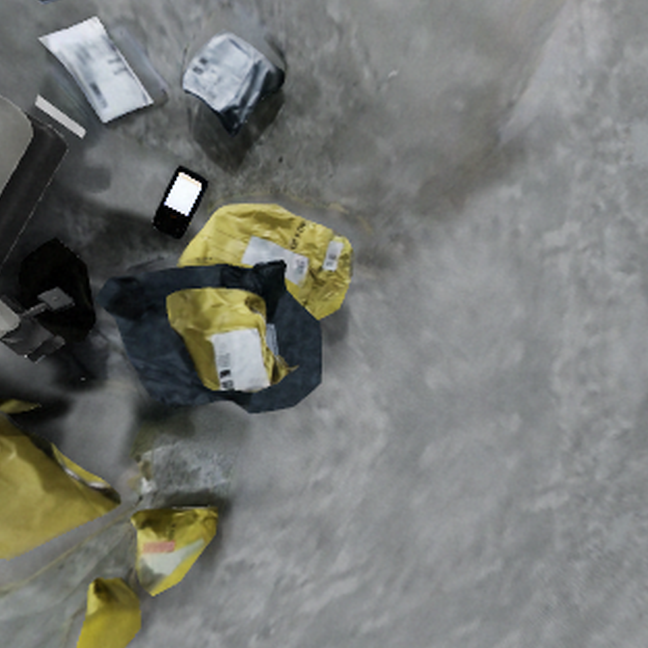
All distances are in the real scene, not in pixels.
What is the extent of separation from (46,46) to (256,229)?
0.553 m

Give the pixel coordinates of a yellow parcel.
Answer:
(237,335)

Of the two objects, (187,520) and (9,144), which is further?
(187,520)

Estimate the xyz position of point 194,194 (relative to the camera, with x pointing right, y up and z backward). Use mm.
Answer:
(-322, 310, -847)

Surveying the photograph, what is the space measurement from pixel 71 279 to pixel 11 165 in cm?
22.8

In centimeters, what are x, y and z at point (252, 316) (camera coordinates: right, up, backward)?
(-14.1, 0.9, -62.0)

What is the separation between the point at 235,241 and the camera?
816mm

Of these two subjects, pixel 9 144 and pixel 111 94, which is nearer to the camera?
pixel 9 144

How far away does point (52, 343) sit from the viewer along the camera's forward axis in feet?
2.502

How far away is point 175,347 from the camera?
76.2cm

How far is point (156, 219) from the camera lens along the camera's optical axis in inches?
32.96

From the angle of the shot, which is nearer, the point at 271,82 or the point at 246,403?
the point at 246,403

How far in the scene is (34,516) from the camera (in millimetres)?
726

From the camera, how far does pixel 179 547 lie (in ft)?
2.589

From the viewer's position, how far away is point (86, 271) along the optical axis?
32.53 inches

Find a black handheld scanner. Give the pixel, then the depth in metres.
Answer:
(171, 210), 0.841 metres

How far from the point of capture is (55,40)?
80.8cm

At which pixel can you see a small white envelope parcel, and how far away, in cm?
[92,63], 81.2 cm

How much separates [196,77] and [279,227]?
36.0 cm

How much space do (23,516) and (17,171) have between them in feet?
2.313
